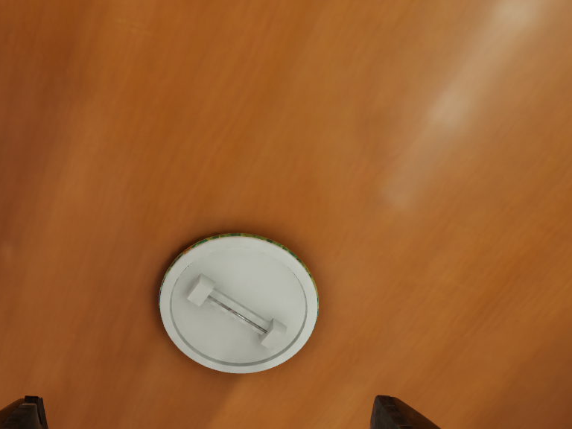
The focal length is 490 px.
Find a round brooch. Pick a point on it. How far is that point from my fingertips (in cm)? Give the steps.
Where the fingertips would meet: at (212, 423), depth ≈ 9.4 cm
Round brooch: at (276, 297), depth ≈ 13.0 cm
Forward = object depth − fingertip depth = 13.0 − 9.4 = 3.6 cm
Right of the fingertips ≈ 1.6 cm
Down from the fingertips ≈ -1.8 cm
Straight-line distance = √(forward² + right² + down²) = √(3.6² + 1.6² + (-1.8)²) = 4.3 cm
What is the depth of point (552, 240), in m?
0.13
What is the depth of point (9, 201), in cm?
12.8
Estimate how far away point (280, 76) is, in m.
0.11
